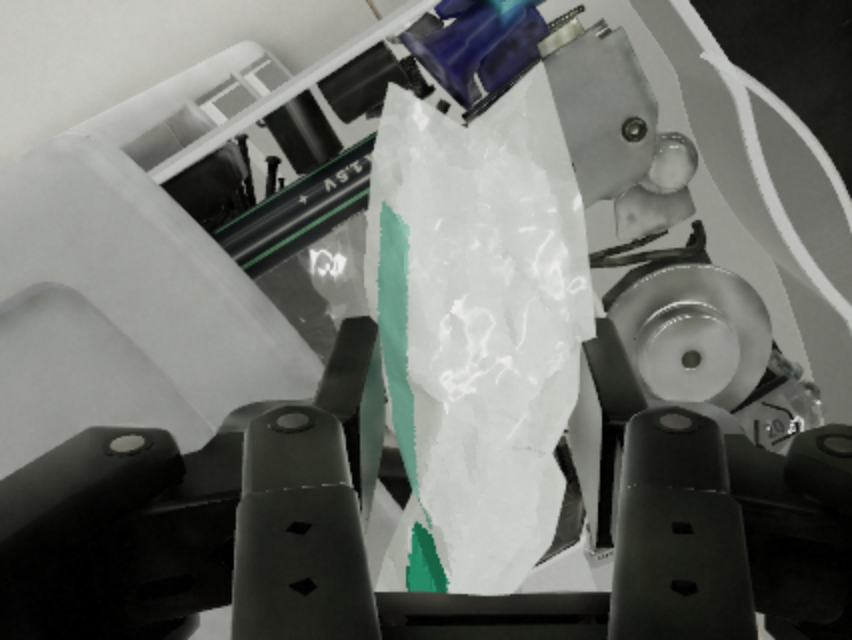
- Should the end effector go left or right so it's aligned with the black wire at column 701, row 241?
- right
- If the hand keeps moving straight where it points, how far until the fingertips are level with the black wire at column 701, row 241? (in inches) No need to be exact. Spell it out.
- three inches
